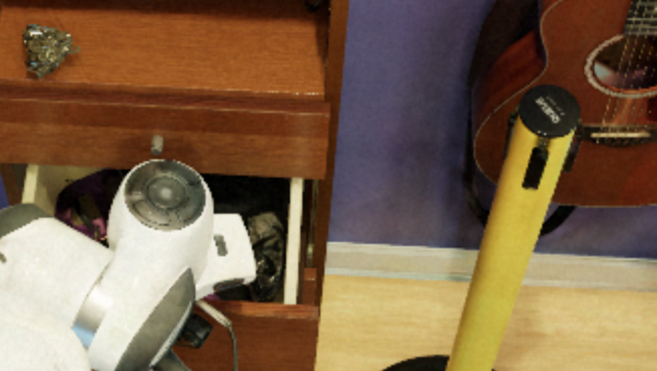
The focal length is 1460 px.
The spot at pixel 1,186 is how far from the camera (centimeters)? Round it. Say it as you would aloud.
two hundred forty-one centimetres

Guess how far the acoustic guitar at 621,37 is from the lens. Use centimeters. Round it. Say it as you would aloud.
one hundred seventy-four centimetres

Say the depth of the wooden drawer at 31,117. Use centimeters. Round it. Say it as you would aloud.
one hundred forty-eight centimetres

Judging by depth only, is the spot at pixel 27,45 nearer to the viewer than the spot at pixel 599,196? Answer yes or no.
yes

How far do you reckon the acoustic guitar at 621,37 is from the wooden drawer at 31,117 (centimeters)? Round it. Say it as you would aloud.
seventy-one centimetres

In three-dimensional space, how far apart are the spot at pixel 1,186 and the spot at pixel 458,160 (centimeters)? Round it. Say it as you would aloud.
seventy-six centimetres

